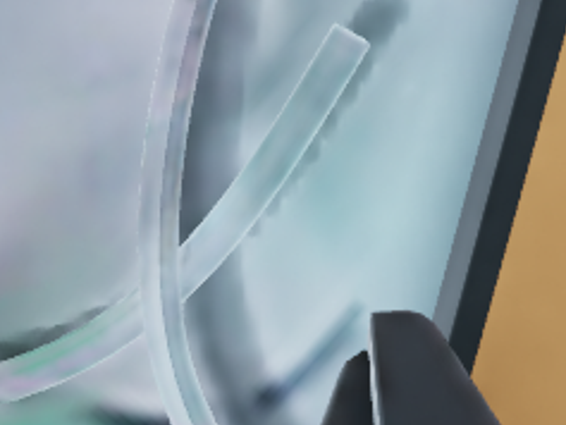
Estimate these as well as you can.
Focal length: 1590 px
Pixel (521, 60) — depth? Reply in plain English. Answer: The camera's distance to pixel (521, 60) comes out to 4.7 inches.
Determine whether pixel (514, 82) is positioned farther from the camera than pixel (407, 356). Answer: Yes.
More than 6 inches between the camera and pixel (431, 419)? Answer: No.
